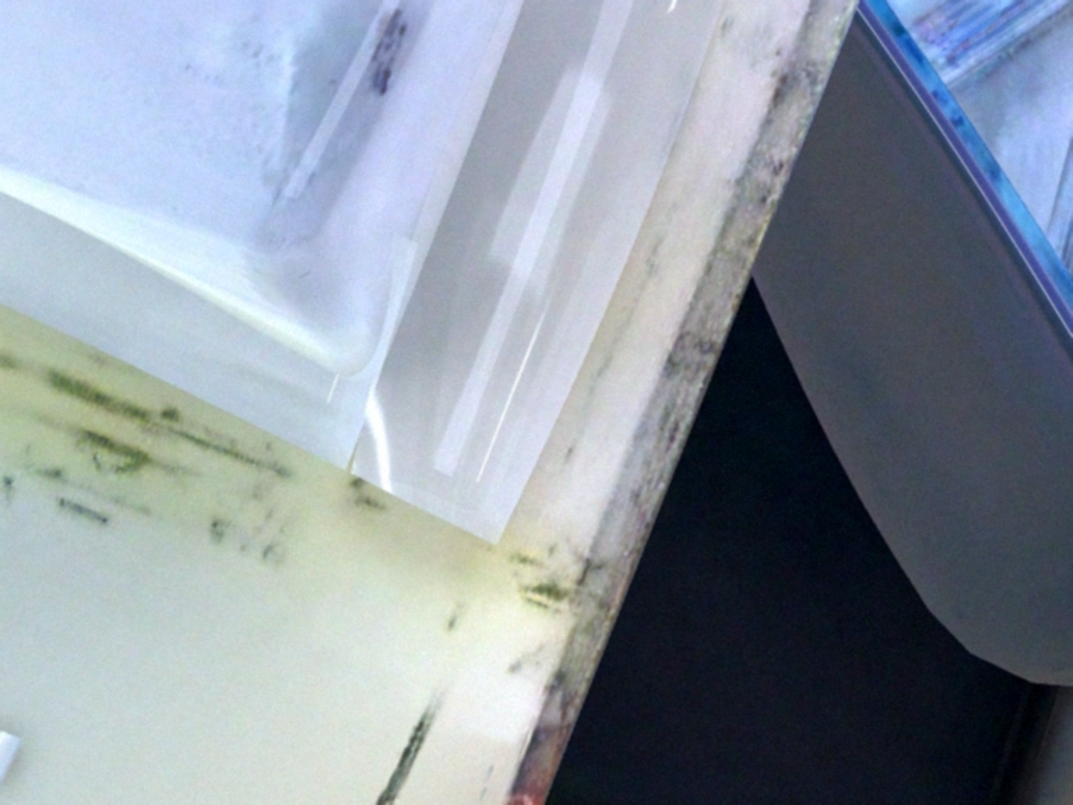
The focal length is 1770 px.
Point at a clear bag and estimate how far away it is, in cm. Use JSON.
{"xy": [591, 77], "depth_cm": 58.5}
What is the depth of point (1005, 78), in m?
1.024
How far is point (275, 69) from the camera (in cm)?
47.2
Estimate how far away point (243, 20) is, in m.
0.479
